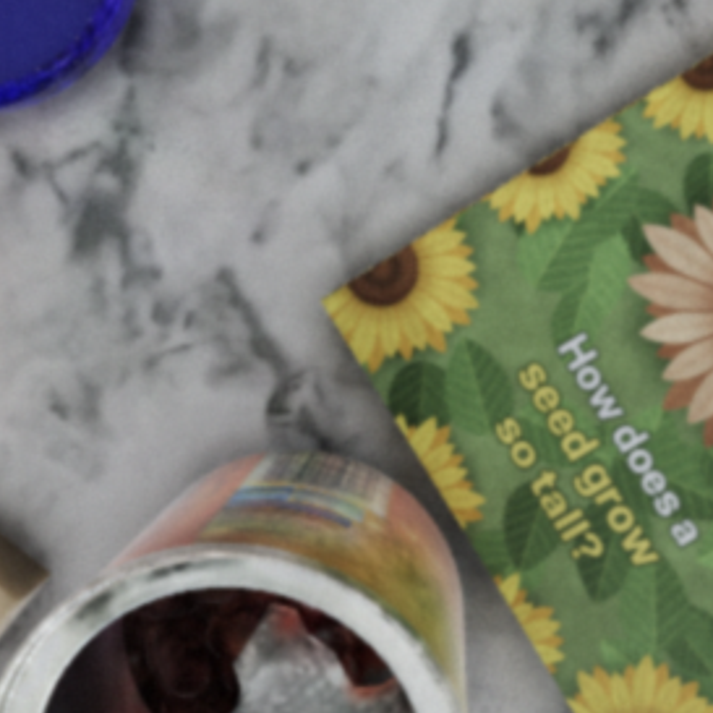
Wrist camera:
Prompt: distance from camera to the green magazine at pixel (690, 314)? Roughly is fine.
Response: It's about 17 centimeters away.

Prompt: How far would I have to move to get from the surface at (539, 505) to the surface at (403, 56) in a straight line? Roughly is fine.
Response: Roughly 11 centimeters in a straight line.

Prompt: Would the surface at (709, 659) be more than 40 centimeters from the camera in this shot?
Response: No.

